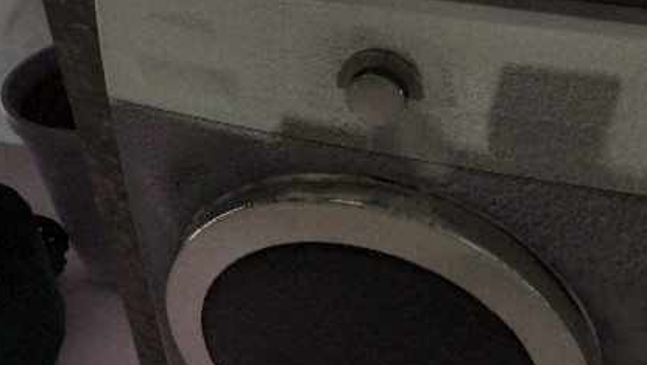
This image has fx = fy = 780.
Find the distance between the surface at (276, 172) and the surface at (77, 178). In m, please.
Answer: 0.675 meters.
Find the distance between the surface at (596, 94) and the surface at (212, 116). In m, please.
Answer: 0.352 meters.
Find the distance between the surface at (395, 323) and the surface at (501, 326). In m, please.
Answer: 0.102 meters.
